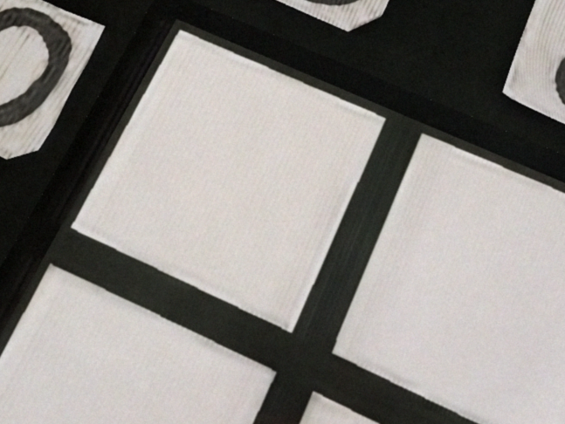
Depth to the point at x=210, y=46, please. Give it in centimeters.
Somewhere near 20.9 cm.
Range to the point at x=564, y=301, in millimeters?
The point at x=564, y=301 sits about 188 mm away.
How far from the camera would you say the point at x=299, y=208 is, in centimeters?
About 19.6 cm.
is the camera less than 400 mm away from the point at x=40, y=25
yep
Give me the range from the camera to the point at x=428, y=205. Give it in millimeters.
It's 196 mm away.
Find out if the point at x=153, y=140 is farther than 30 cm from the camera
nope
